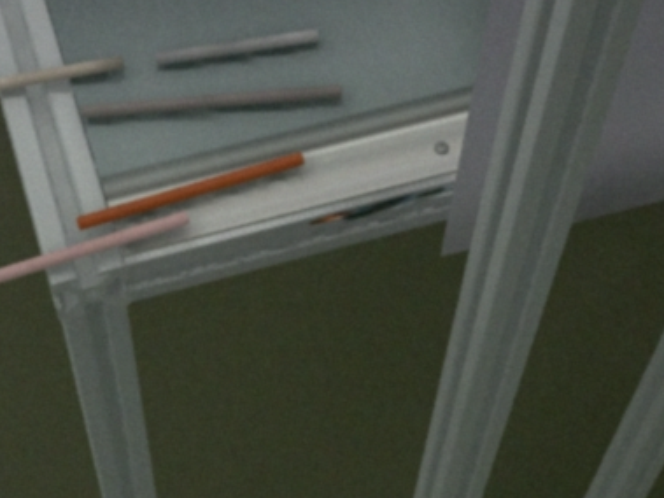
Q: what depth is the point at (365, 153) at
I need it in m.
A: 0.910 meters
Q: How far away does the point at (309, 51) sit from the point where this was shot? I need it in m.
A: 0.950 meters
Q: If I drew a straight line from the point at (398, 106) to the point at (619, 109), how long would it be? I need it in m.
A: 0.137 meters
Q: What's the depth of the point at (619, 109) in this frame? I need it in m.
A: 0.876 meters
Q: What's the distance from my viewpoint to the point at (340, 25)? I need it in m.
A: 0.963 meters
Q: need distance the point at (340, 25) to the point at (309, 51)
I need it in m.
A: 0.030 meters
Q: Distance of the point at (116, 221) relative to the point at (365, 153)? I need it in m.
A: 0.158 meters
